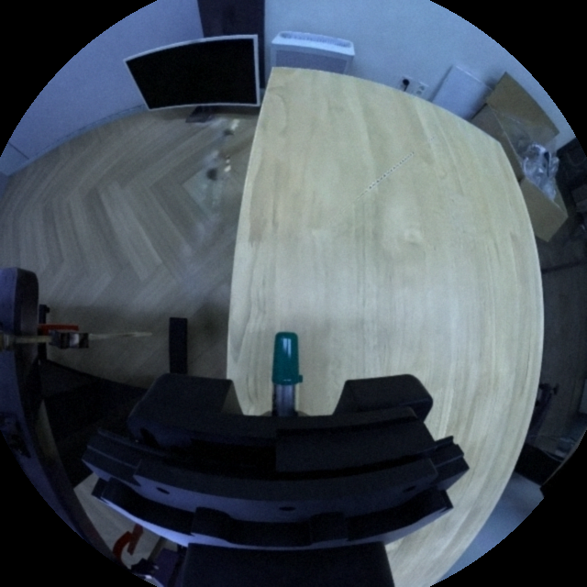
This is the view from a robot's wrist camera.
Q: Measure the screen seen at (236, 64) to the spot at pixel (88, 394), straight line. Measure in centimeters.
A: 159.5 cm
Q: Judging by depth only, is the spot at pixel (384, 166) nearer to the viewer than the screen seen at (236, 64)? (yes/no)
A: Yes
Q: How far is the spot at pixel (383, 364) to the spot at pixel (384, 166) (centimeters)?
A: 21.5 cm
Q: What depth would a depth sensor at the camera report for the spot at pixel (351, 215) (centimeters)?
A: 20.2 cm
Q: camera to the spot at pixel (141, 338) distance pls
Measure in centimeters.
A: 81.8 cm
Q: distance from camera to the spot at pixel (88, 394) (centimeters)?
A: 61.3 cm
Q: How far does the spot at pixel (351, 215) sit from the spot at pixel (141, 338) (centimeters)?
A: 99.5 cm
